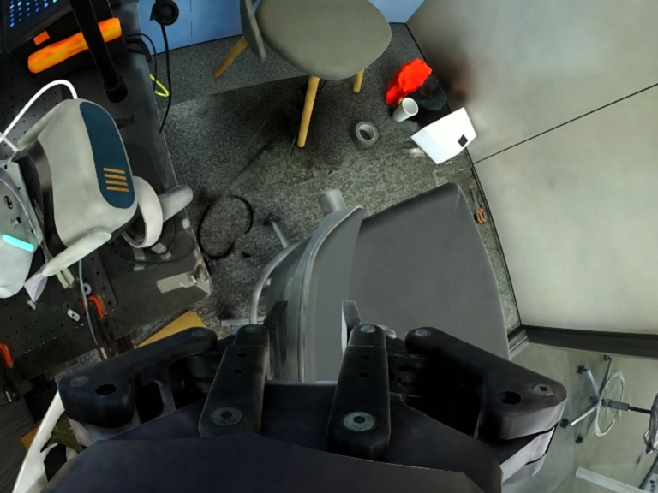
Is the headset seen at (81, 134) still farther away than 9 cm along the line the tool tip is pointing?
Yes.
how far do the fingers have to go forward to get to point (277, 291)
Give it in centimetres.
24.1 cm.
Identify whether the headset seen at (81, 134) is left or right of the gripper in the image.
Left.
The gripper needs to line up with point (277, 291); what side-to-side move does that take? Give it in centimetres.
Left: 5.7 cm.
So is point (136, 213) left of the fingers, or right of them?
Left.
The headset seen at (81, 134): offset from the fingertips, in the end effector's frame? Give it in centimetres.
Left: 24.8 cm, up: 13.4 cm, forward: 12.6 cm.
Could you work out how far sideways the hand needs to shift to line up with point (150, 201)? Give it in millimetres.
Left: 209 mm.
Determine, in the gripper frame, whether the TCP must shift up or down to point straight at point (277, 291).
Down.
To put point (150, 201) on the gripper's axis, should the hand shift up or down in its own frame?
Up.
